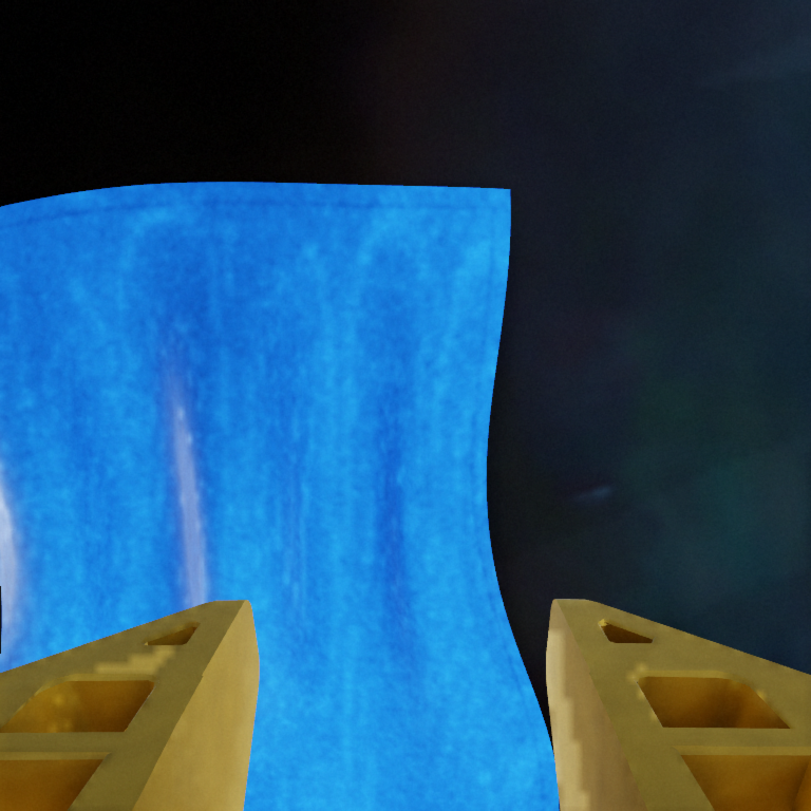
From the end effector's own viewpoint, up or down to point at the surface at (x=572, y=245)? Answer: Up
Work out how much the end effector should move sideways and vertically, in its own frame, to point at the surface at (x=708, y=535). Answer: Right 84 millimeters, then down 59 millimeters
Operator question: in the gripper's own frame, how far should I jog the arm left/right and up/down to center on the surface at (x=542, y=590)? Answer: Right 39 millimeters, then down 76 millimeters
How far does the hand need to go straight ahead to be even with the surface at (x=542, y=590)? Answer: Approx. 87 millimeters
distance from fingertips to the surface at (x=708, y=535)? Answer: Approx. 138 millimeters
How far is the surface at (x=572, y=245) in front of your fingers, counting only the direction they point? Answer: Approx. 120 millimeters
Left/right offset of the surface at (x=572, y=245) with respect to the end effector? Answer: Right 44 millimeters
